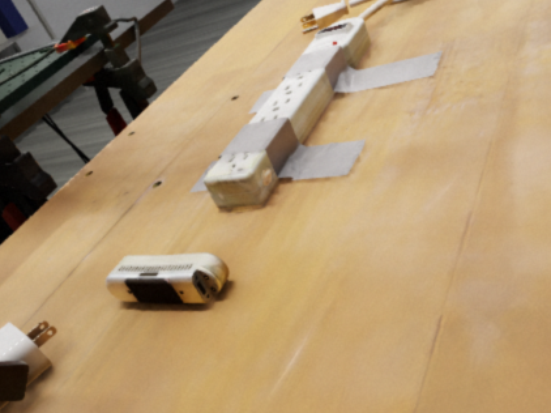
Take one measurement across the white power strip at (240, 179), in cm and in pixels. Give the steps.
Real span ≈ 5.2 cm
Endpoints: (205, 186), (275, 174)
Span in pixels = sqrt((275 - 205)^2 + (186 - 174)^2) = 71 px
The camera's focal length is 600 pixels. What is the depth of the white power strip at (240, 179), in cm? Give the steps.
Distance = focal length * real span / span in pixels = 600 * 5.2 / 71 = 43.9 cm
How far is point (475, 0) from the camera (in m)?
0.599
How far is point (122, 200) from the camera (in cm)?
54.1
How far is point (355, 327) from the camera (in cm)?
30.0
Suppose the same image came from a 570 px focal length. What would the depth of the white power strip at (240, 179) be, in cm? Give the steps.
Distance = focal length * real span / span in pixels = 570 * 5.2 / 71 = 41.7 cm
